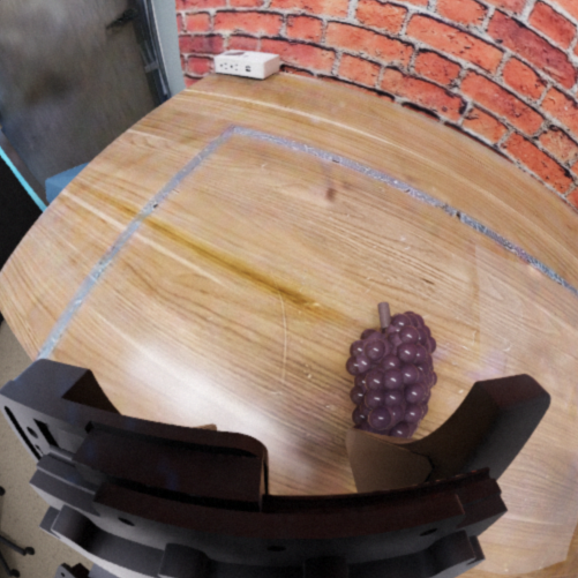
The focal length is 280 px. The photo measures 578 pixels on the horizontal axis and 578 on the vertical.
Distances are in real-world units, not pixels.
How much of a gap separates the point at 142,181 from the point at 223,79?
36.0 cm

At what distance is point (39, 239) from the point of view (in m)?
0.32

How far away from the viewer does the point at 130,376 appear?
249mm

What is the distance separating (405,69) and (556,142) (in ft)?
1.12

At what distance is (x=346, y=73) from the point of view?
18.76 inches

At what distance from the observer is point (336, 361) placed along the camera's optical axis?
0.26 m

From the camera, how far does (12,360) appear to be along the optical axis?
0.99 metres

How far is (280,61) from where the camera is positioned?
51.7 centimetres

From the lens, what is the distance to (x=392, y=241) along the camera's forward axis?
0.32 meters

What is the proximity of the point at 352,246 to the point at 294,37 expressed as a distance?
1.723 ft

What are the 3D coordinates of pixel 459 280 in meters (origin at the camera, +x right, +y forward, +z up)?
(0.210, 0.304, 0.010)

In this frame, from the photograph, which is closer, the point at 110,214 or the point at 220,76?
the point at 110,214

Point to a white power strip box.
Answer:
(265,61)

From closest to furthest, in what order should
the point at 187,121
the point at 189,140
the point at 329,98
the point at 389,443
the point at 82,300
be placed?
the point at 389,443 → the point at 82,300 → the point at 189,140 → the point at 187,121 → the point at 329,98

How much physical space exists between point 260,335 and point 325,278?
92 mm

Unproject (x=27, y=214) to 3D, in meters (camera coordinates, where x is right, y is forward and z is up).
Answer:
(-1.424, 1.023, 0.408)

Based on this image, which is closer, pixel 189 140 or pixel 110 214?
pixel 110 214

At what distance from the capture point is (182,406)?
24.0cm
